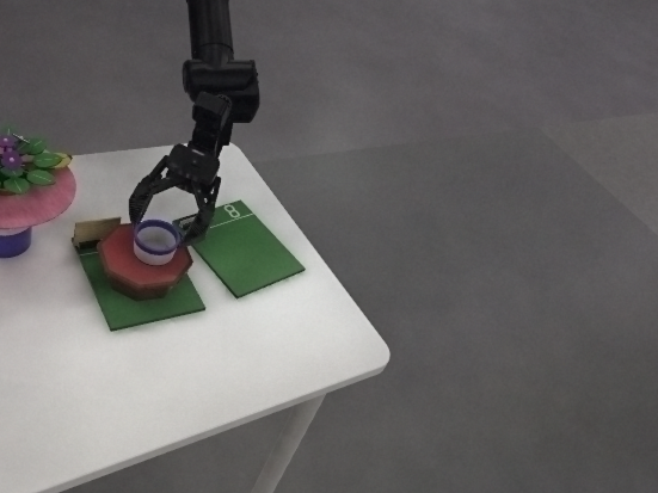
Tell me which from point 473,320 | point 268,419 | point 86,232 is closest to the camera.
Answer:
point 86,232

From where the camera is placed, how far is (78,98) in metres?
2.66

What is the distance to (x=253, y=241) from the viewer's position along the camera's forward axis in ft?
4.03

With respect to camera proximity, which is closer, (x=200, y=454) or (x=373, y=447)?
(x=200, y=454)

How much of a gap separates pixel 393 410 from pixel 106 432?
1.32 metres

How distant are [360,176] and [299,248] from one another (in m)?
1.68

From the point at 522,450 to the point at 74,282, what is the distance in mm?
1575

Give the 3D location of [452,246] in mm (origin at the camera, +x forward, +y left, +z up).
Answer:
(2768, -484, 0)

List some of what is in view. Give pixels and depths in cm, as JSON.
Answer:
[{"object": "thin rectangular board", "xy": [90, 230], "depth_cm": 107.9}, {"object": "riser", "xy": [137, 273], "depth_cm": 102.1}, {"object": "mat", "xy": [136, 313], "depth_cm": 103.1}, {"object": "potted plant", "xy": [0, 183], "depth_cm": 93.1}]

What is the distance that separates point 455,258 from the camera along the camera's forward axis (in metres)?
2.72

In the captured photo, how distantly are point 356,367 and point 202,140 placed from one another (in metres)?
0.44

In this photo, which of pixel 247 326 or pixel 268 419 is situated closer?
pixel 247 326

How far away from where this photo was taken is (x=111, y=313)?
1.02 metres

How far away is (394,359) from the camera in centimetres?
223.7

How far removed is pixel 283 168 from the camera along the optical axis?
2772mm

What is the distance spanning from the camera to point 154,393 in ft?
3.12

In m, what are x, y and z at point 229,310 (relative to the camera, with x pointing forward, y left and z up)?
(1.104, 0.158, -0.103)

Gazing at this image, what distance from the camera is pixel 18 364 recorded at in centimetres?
91.6
